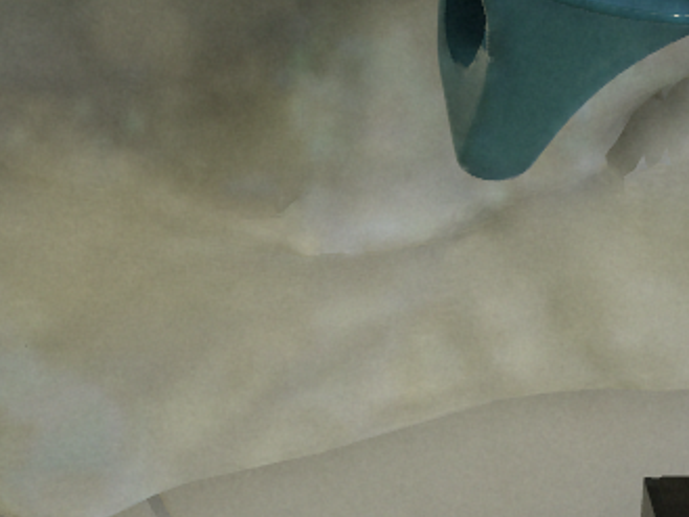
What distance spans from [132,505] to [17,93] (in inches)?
4.31

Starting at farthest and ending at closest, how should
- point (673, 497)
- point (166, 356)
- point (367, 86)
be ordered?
1. point (166, 356)
2. point (367, 86)
3. point (673, 497)

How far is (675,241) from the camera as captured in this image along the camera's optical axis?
0.827 ft

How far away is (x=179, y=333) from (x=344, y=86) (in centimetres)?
6.8

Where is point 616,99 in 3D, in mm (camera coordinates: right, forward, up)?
(40, 227, 23)

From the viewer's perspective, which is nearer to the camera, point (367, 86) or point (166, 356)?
point (367, 86)

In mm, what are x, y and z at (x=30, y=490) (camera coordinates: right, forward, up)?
(-56, 281, -42)

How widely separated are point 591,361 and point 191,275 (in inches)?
3.10

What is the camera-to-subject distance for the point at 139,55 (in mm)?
211

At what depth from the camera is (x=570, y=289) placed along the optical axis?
26.5 cm

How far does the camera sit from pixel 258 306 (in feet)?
0.84

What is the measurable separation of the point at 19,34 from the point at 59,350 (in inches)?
2.70

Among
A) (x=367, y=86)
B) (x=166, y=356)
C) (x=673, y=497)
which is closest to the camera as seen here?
(x=673, y=497)

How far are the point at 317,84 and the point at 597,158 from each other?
49mm

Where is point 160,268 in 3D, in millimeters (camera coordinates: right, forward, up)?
(-28, 237, -2)

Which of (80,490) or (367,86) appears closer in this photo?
(367,86)

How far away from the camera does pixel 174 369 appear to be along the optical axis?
272 millimetres

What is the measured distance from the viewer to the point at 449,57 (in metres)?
0.17

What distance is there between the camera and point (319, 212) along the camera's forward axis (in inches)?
8.52

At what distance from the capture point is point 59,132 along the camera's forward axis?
0.701 feet

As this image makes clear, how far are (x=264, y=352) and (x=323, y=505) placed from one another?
5.7cm

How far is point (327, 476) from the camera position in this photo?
0.31m
